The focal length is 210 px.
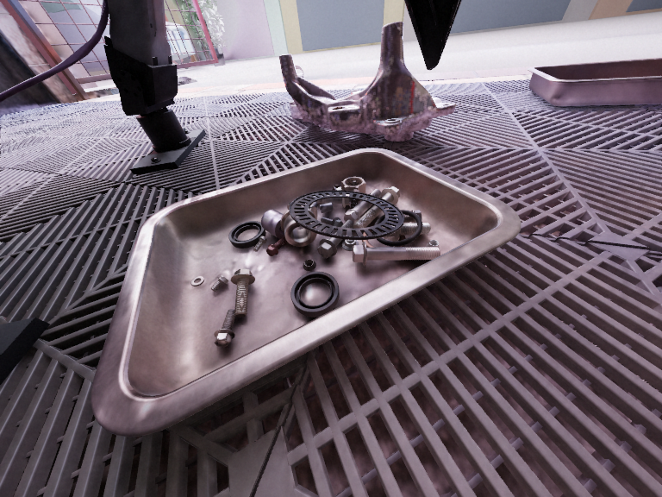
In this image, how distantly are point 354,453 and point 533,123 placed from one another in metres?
0.524

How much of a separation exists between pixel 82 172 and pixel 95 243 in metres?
0.292

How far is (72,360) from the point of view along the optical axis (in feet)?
0.446

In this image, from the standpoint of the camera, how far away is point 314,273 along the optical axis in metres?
0.156

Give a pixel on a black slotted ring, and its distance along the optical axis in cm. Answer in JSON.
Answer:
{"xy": [310, 195], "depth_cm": 19.9}

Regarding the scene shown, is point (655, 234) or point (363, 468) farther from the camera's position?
point (655, 234)

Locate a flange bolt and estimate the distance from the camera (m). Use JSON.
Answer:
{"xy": [240, 275], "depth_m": 0.150}

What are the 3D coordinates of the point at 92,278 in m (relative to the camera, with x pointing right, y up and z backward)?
(-0.215, -0.027, -0.188)

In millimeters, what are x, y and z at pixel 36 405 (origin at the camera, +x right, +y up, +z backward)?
(-168, -90, -119)

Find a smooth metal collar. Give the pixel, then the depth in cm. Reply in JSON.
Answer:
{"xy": [271, 218], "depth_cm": 18.8}

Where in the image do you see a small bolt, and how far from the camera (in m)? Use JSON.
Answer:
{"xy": [226, 337], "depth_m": 0.124}

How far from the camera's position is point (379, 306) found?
0.345ft

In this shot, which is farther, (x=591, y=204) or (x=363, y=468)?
(x=591, y=204)

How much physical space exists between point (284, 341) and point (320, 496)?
2.44 inches

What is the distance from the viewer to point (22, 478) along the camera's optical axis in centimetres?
9.8

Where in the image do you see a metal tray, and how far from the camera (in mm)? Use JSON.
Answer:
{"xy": [632, 81], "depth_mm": 352}

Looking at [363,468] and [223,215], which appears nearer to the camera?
[363,468]

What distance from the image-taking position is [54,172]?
0.412 m

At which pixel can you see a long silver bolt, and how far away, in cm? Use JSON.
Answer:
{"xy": [358, 255], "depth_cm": 15.6}

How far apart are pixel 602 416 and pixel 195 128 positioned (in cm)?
80.0

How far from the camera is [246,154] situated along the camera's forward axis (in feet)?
1.247

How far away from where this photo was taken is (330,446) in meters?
0.109

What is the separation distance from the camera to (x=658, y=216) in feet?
0.585
